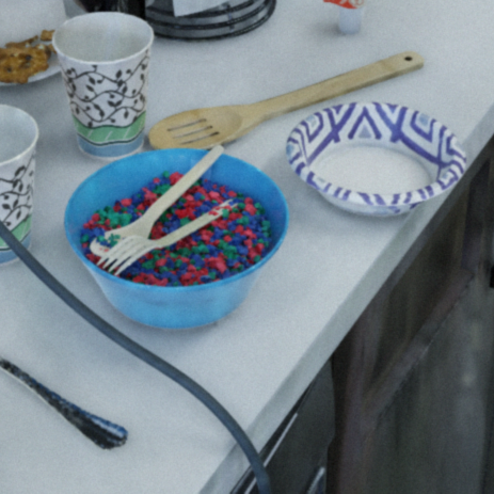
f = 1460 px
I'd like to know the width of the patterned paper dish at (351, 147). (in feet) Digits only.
0.5
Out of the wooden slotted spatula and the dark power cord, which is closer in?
dark power cord
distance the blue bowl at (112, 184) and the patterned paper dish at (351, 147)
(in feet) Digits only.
0.8
